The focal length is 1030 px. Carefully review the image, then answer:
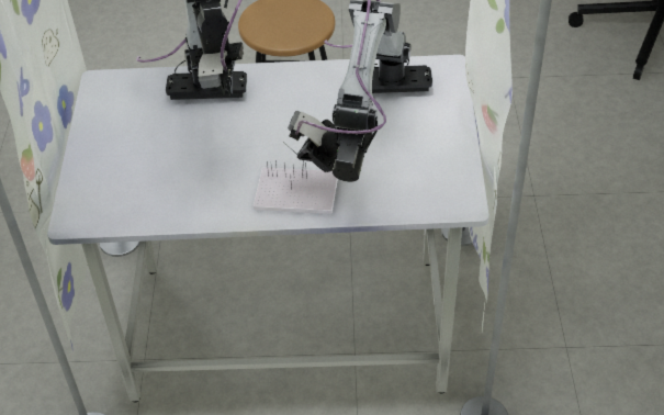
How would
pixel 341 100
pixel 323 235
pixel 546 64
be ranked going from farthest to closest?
pixel 546 64 → pixel 323 235 → pixel 341 100

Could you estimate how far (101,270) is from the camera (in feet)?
7.957

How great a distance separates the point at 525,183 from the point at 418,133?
3.311 ft

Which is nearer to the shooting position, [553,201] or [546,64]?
[553,201]

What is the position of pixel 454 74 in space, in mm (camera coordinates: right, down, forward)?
(312, -339, 2609)

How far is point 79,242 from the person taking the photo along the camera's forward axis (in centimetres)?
226.5

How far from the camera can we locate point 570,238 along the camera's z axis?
3.200 metres

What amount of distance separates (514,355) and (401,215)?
0.827 m

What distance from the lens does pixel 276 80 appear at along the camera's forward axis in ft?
8.568

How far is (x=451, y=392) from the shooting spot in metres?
2.825

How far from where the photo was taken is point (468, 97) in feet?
8.354

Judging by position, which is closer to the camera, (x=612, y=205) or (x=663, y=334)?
(x=663, y=334)

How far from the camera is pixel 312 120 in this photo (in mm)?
2193

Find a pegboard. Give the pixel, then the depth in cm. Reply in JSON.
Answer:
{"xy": [308, 195], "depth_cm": 230.9}

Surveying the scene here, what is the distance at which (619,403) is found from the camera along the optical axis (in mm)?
2787

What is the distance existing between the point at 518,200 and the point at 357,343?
959 millimetres

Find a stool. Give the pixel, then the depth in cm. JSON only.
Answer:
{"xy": [303, 21], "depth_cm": 325.6}

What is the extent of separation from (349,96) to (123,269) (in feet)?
4.416

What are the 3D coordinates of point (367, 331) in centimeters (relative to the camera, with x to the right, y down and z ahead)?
(10.2, 35.8, 297.7)
